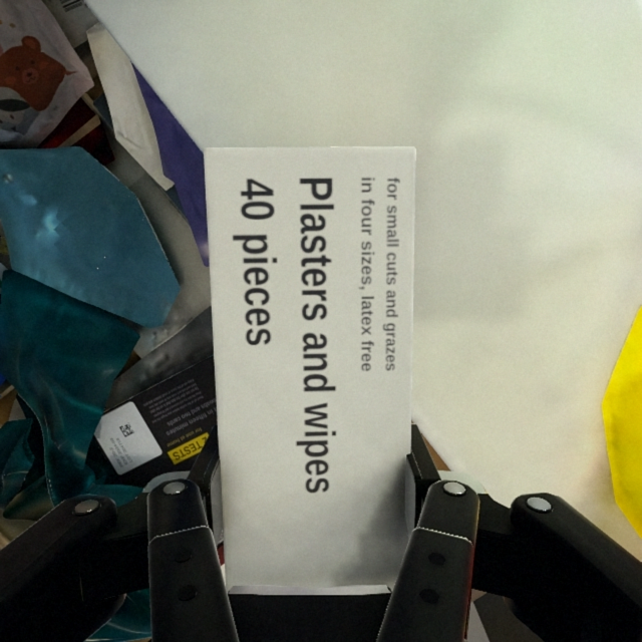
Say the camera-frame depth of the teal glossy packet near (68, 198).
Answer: 35.7 centimeters.
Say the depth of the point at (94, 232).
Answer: 36.6 centimeters.
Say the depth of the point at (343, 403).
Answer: 13.1 centimeters.
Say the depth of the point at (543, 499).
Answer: 10.7 centimeters.
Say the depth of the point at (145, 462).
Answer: 40.9 centimeters.
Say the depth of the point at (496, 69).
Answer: 21.3 centimeters.
